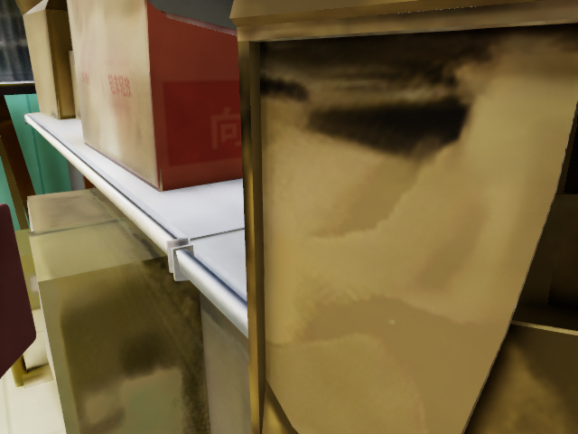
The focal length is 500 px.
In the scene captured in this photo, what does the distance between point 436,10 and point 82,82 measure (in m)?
0.59

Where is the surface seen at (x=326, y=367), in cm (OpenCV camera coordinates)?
(0.9, 3.6, 11.9)

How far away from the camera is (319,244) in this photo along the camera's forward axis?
11.3 cm

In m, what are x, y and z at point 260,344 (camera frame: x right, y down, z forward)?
(-0.007, 0.033, 0.128)

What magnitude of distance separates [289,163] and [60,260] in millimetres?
584

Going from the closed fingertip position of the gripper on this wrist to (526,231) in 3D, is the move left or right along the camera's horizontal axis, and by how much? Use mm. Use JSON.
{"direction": "right", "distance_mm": 37}

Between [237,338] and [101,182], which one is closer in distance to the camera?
[101,182]

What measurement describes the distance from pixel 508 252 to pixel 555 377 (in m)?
0.03

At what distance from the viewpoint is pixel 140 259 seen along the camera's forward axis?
0.62 metres

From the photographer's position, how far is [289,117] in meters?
0.11

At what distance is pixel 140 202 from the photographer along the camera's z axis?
0.40m

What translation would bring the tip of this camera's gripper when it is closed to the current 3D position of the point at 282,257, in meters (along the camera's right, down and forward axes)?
(-0.007, 0.001, 0.044)

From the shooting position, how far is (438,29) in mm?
86

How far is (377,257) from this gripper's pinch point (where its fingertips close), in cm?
3.3

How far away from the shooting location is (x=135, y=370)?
0.65 m

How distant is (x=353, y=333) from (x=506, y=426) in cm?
3.5

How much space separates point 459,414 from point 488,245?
0.114 ft

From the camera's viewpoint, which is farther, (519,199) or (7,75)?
(7,75)

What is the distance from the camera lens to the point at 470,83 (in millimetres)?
88

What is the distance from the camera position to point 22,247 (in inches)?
66.45

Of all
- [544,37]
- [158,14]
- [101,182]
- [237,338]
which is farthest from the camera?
[237,338]

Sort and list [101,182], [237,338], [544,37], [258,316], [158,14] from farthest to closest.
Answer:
1. [237,338]
2. [101,182]
3. [158,14]
4. [258,316]
5. [544,37]

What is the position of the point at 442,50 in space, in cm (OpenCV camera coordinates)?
(2.7, -3.0, 9.0)

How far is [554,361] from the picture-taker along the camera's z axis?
95mm

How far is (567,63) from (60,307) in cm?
60.1

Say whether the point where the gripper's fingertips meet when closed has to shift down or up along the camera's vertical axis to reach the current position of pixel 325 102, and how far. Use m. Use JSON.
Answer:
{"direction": "up", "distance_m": 0.032}

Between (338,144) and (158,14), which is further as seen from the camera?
(158,14)
